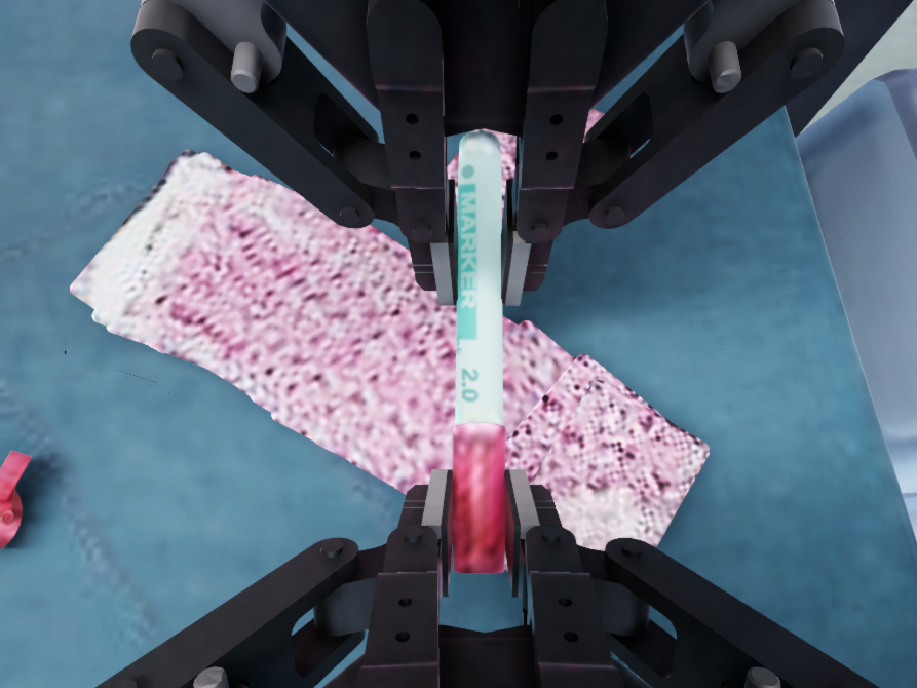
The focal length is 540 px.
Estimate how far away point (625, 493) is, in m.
0.221
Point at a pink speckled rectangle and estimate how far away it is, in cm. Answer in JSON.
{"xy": [560, 406], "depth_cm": 23.0}
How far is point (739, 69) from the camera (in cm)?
10.0
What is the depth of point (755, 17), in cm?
9.7
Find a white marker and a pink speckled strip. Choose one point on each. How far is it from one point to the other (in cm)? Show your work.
White marker: pixel (470, 320), depth ≈ 17.1 cm
Pink speckled strip: pixel (317, 380), depth ≈ 23.5 cm
Difference in the image plane ≈ 6.8 cm
Depth difference = 23.5 − 17.1 = 6.4 cm
Total distance = √(difference in the image plane² + depth difference²) = √(6.8² + 6.4²) = 9.3 cm
